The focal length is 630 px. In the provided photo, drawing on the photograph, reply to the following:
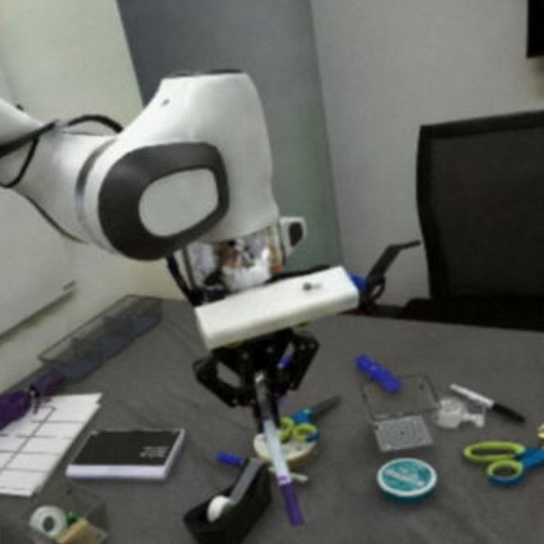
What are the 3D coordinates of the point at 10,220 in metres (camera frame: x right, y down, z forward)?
(-0.580, -0.114, 1.372)

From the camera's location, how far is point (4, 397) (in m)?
1.234

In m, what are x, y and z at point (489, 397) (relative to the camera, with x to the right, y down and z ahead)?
(0.343, 0.211, 1.076)

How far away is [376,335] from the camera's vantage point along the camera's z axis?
1329 millimetres

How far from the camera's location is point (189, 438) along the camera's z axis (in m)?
1.095

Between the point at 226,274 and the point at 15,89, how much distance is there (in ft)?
3.483

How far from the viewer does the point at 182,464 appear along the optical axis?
3.371 ft

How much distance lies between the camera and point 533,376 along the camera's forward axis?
1.113 m

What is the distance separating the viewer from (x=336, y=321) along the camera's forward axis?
141.2 cm

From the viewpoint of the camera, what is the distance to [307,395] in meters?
1.164

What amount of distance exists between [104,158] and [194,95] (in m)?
0.085

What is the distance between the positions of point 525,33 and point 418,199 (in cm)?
64.2

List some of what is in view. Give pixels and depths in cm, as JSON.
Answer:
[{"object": "clear divided tray", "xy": [71, 353], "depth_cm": 146.9}, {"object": "clear small square box", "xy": [413, 397], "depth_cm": 104.0}, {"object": "chair", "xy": [498, 254], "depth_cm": 194.4}]

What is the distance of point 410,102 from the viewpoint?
8.072 ft
